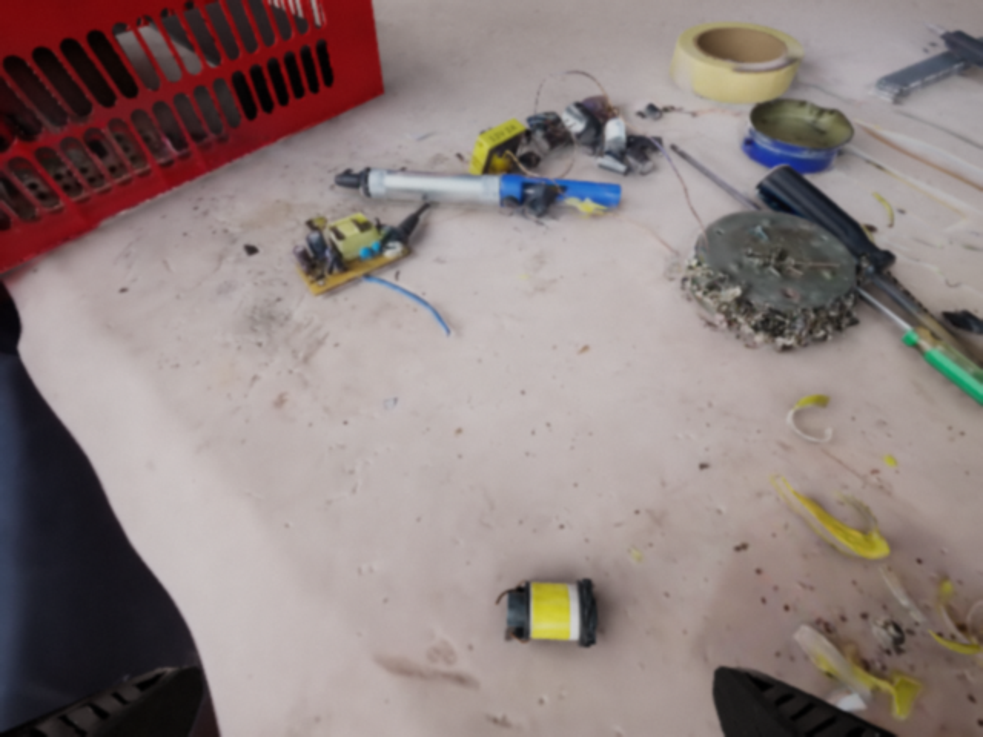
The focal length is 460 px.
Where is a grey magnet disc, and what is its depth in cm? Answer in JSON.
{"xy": [784, 257], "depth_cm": 22.6}
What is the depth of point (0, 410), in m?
0.239
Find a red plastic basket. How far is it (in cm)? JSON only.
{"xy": [40, 16], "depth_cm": 22.1}
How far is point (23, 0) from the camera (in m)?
0.214
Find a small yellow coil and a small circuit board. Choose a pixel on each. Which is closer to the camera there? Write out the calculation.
Small yellow coil: pixel (559, 618), depth: about 14.5 cm
Small circuit board: pixel (367, 238), depth: about 26.3 cm
Depths: 14.5 < 26.3
Answer: small yellow coil
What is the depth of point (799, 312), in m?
0.205
